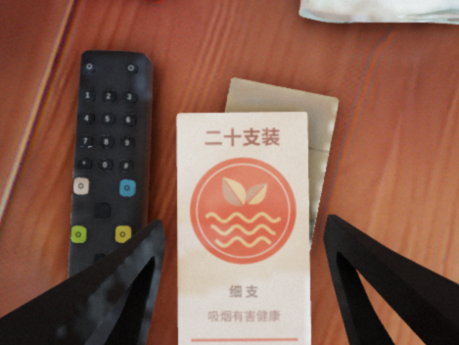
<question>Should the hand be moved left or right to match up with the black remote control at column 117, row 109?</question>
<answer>left</answer>
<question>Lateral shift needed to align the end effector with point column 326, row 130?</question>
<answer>right: 3.9 centimeters</answer>
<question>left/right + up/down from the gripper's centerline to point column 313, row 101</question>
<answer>right: 3.3 centimeters; up: 4.4 centimeters</answer>
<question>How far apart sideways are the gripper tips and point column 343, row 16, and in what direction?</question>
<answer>right: 5.4 centimeters</answer>
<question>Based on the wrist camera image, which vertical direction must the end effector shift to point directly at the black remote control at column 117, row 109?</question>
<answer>up</answer>
